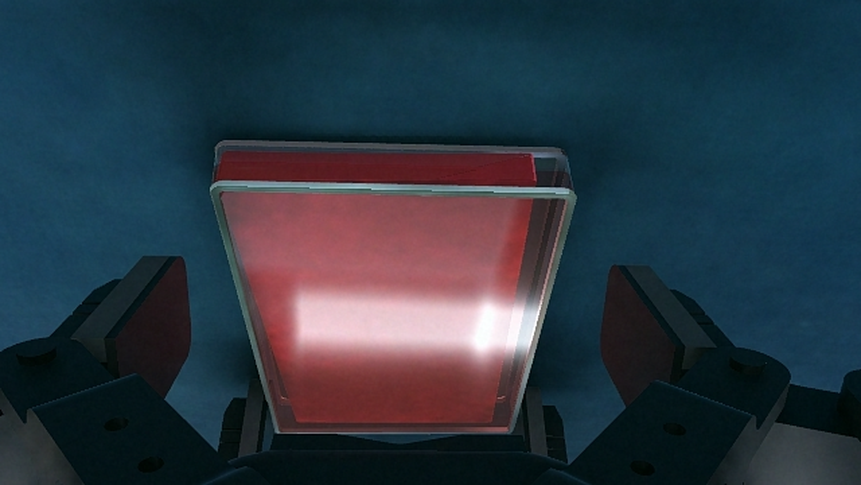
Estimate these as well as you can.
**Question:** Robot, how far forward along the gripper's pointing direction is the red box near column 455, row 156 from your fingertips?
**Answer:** about 0.7 centimeters

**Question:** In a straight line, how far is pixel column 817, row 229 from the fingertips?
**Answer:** about 10.6 centimeters

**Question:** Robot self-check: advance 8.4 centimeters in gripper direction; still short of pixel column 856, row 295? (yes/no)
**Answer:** no

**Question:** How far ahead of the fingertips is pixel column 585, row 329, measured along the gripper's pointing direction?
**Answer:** about 4.9 centimeters

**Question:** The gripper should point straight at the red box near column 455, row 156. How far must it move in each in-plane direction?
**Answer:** right 1.2 centimeters; up 2.7 centimeters

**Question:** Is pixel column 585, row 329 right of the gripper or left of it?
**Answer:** right

